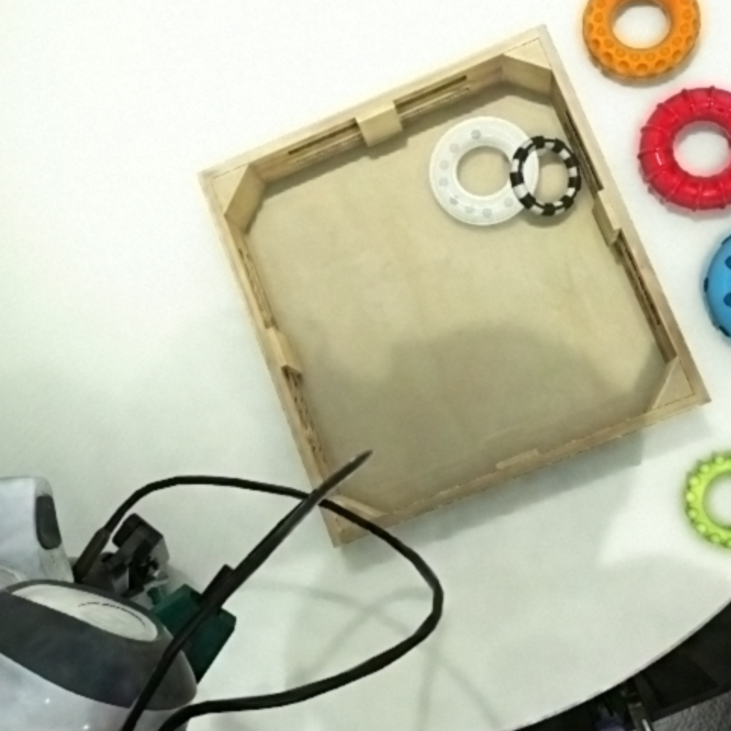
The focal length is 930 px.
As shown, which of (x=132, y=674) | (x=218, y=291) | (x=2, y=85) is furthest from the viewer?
(x=2, y=85)

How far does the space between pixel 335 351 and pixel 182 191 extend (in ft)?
0.61

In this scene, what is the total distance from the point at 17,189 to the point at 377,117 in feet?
1.05

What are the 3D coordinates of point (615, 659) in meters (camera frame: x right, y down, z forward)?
(0.183, 0.215, 0.671)

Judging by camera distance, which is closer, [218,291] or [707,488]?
[707,488]

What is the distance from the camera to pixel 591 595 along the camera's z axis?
679mm

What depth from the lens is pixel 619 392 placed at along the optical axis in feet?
2.27

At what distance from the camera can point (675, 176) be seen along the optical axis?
678 mm

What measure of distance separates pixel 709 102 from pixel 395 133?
23.7 centimetres

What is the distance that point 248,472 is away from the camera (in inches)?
28.81

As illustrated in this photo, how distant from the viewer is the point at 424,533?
70.4 centimetres

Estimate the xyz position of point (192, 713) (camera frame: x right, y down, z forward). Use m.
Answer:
(-0.068, 0.137, 0.365)

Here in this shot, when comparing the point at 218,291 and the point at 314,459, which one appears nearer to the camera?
the point at 314,459

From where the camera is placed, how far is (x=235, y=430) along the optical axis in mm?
737

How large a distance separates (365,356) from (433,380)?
0.06 m

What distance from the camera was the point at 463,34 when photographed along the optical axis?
74.5 centimetres

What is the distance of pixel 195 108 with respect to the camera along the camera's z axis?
77.5cm
